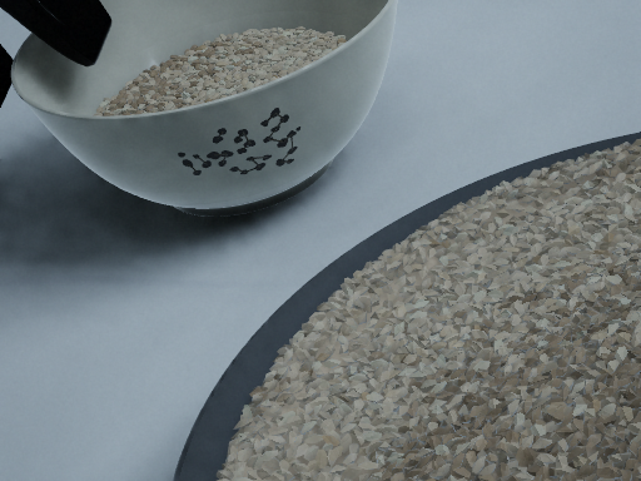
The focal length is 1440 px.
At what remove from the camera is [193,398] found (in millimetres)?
387

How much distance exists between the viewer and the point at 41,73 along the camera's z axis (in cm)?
47.2

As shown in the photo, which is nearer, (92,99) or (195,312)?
(195,312)

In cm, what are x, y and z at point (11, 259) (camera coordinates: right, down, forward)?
(-10.1, 0.6, 47.2)

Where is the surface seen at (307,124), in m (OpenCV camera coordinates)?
(-0.004, -0.034, 0.422)

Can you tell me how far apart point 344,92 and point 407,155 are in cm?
5.2

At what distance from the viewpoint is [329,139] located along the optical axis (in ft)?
1.428

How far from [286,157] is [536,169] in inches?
3.41

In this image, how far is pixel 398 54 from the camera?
0.533m

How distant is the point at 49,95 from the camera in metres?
0.469

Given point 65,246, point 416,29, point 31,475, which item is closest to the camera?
point 31,475

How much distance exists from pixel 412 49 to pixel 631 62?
8.6cm

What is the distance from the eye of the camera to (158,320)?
0.423 meters

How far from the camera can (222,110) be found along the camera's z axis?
15.91 inches

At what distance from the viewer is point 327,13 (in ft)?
1.629

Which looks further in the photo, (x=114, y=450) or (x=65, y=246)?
(x=65, y=246)

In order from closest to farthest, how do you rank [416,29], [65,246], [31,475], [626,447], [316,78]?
[626,447] → [31,475] → [316,78] → [65,246] → [416,29]

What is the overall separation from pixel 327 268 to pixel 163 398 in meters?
0.067

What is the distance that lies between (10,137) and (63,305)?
0.131 meters

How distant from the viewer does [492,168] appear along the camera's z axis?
17.71 inches

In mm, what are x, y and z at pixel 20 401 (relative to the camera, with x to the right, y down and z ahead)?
(-84, 45, 405)

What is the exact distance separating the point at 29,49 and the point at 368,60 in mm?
118
